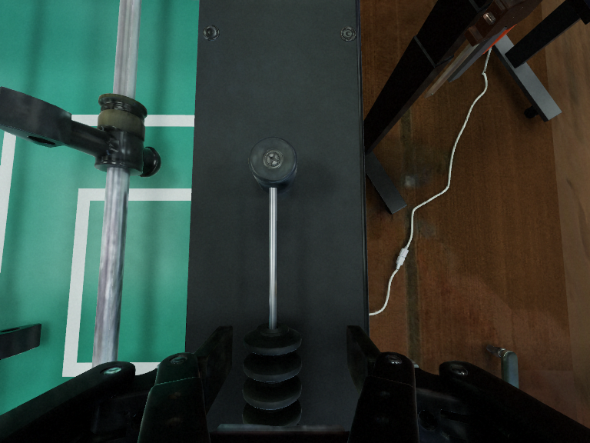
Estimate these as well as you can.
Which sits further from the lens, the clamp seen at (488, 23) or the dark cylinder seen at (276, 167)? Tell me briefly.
The clamp.
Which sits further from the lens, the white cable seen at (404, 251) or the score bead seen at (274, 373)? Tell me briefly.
The white cable.
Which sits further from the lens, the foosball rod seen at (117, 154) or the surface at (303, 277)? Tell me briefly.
The foosball rod seen at (117, 154).
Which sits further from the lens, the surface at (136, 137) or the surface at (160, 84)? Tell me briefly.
The surface at (160, 84).
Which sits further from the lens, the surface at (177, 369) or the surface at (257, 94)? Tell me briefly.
The surface at (257, 94).
